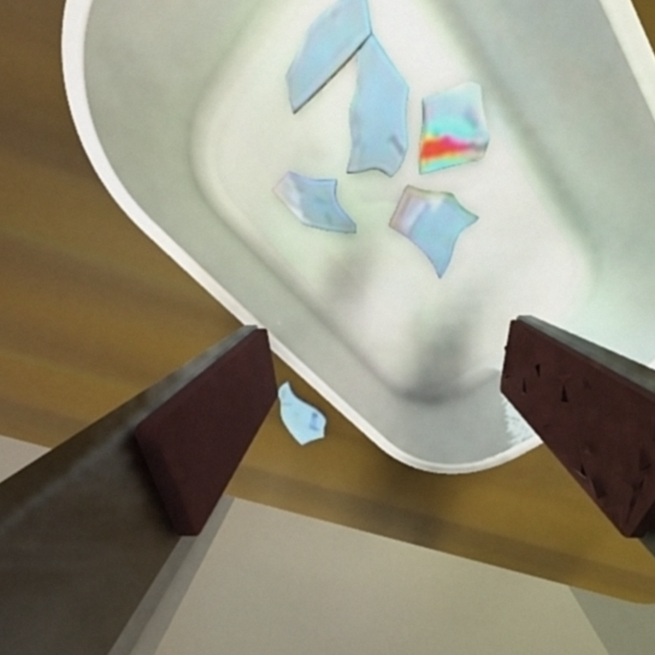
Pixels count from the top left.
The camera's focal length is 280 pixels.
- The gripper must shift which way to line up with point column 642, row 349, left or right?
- Right
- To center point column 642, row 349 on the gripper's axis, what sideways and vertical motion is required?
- 4.9 in right, 0.7 in down
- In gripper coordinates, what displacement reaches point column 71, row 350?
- 8.8 in left, 1.9 in down, 4.4 in forward
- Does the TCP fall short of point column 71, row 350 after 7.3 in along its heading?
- No
